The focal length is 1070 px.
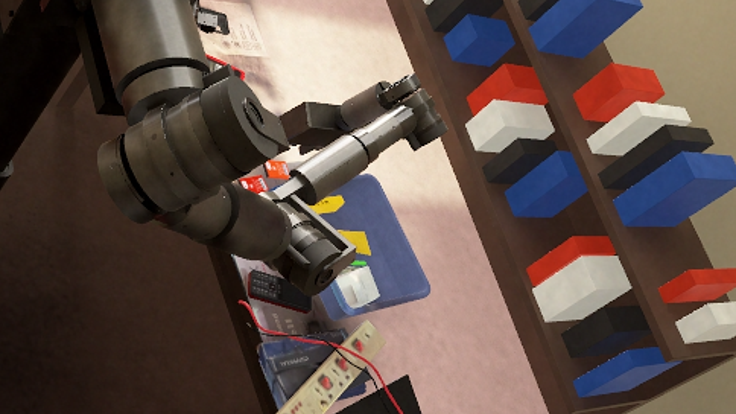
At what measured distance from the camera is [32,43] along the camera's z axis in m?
1.383

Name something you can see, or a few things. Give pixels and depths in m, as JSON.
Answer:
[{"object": "keypad phone", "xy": [280, 286], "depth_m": 1.740}, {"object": "cream power strip", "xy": [335, 384], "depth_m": 1.640}]

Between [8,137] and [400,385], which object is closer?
[8,137]

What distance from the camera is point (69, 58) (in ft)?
4.710

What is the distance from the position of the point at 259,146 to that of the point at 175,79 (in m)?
0.115

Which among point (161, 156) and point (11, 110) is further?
point (11, 110)

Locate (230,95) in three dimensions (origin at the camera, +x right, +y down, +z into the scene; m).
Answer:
(-0.134, -0.109, 1.046)

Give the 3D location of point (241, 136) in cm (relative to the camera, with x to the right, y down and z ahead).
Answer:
(-12.3, -6.8, 104.0)

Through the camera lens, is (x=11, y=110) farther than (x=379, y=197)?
No

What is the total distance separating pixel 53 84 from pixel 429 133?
0.543m

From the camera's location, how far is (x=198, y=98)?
3.471 feet

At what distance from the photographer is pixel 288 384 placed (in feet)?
5.335

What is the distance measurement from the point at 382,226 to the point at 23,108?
2.238ft

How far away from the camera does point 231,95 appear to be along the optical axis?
105.0cm

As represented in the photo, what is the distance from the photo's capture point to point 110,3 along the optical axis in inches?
44.36

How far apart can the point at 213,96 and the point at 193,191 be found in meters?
0.096

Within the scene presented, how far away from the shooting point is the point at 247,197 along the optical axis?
1.270m

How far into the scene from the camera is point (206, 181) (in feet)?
3.518
